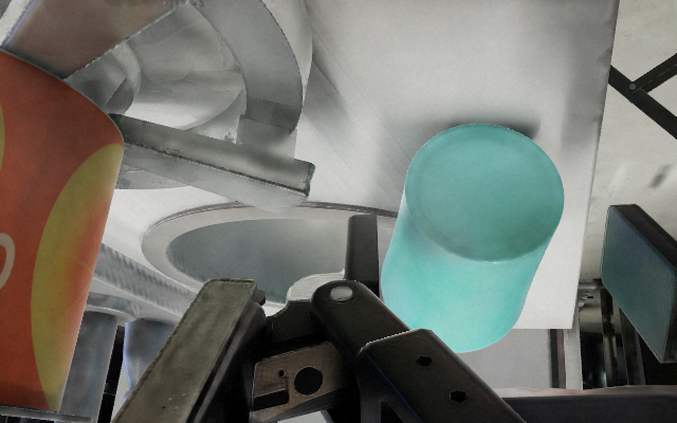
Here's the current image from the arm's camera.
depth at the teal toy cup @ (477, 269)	0.154 m
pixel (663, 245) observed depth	0.137 m
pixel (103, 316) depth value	0.322 m
